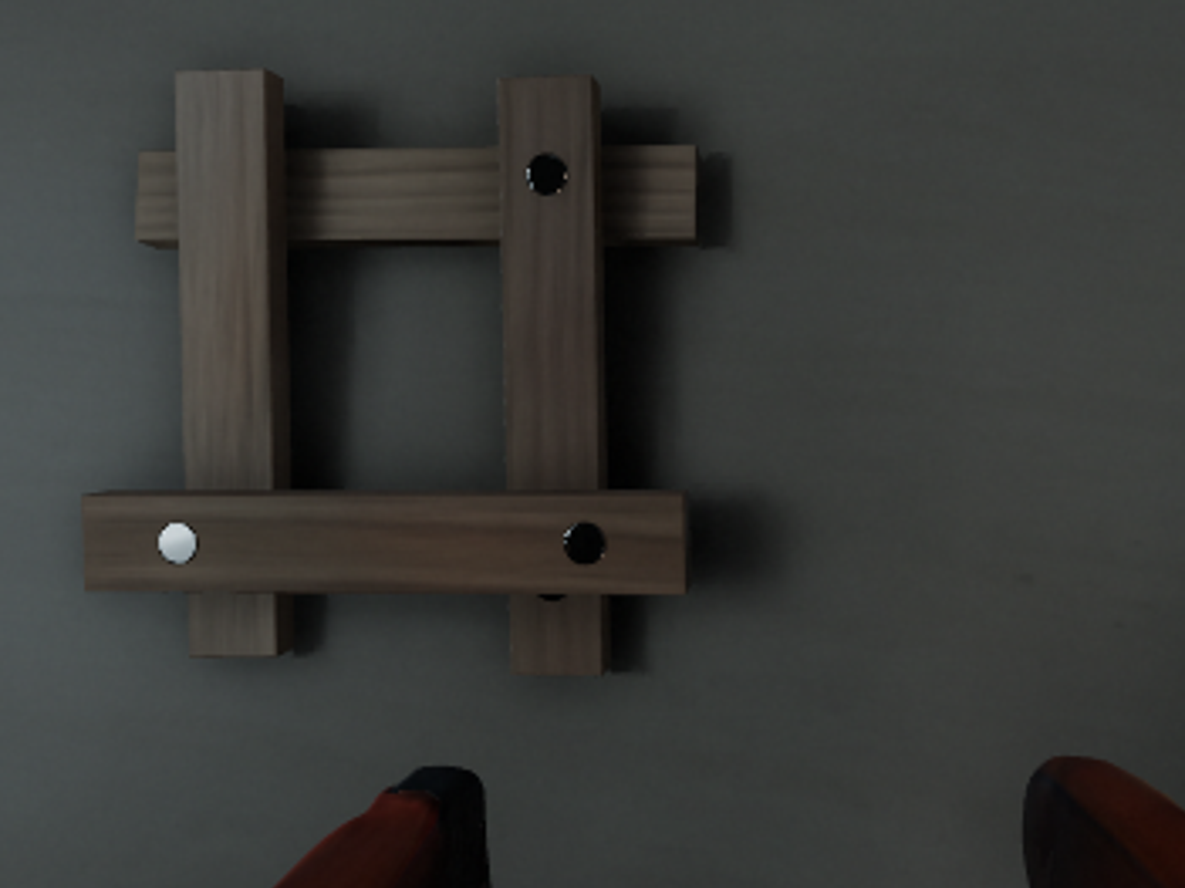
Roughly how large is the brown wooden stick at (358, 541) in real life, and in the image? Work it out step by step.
Physical span ≈ 10.9 cm
Opposite edges: (85, 541), (687, 541)
Span in pixels = 687 − 85 = 602 px
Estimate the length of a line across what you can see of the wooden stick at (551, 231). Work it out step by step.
Physical span ≈ 7.4 cm
Opposite edges: (548, 75), (557, 489)
Span in pixels = √((557 − 548)² + (489 − 75)²) = 414 px
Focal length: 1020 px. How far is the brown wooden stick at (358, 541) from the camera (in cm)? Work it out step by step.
Depth = focal length × physical span / span in pixels = 1020 × 10.9 / 602 = 18.5 cm
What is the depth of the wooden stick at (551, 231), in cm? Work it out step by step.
Depth = focal length × physical span / span in pixels = 1020 × 7.4 / 414 = 18.2 cm
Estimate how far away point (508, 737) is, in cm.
19.4
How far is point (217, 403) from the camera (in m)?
0.189
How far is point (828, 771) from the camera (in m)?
0.189
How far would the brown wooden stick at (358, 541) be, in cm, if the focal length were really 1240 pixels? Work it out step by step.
Depth = focal length × physical span / span in pixels = 1240 × 10.9 / 602 = 22.5 cm
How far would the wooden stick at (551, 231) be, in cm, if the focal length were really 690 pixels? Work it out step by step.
Depth = focal length × physical span / span in pixels = 690 × 7.4 / 414 = 12.3 cm
